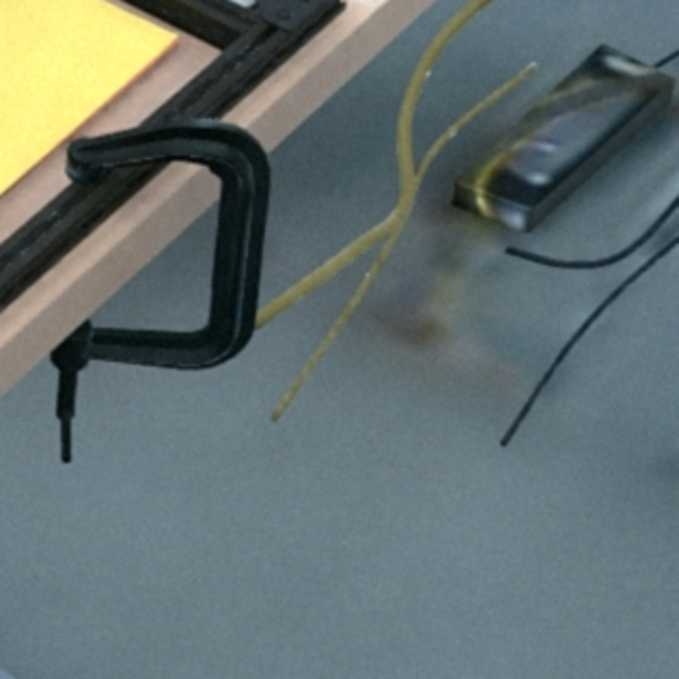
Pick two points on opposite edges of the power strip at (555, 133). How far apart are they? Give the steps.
Actual span ≈ 8.1 cm
Edge pixels: (532, 108), (593, 174)
Apparent span = √((593 - 532)² + (174 - 108)²) = 90 px
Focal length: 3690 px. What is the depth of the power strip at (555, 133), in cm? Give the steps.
Depth = focal length · actual span / apparent span = 3690 · 8.1 / 90 = 332.1 cm
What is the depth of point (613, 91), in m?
3.24
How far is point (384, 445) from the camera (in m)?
2.93
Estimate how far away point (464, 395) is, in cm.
298.1
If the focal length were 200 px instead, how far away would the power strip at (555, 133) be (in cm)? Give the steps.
Depth = focal length · actual span / apparent span = 200 · 8.1 / 90 = 18.0 cm
